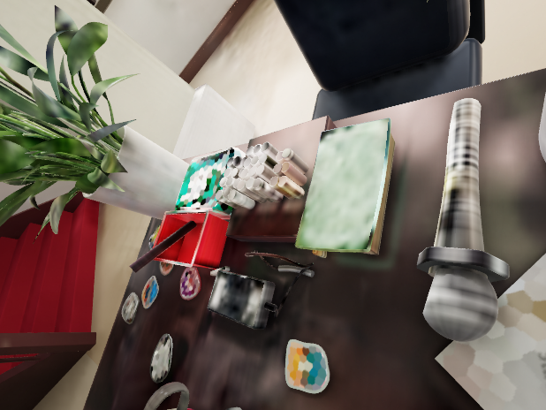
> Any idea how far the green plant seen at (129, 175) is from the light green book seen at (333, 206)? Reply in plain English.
Somewhere around 399 millimeters.
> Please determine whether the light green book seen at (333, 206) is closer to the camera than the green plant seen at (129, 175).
Yes
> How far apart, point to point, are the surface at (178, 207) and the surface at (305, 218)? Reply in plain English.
Around 288 millimeters, point to point.
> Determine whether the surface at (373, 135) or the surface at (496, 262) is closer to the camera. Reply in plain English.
I'd say the surface at (496, 262).
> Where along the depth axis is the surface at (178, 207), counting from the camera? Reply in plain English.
About 492 millimeters.
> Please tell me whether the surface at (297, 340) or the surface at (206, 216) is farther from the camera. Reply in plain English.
That would be the surface at (206, 216).
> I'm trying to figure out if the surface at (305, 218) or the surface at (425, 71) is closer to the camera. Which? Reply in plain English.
The surface at (305, 218) is nearer the lens.
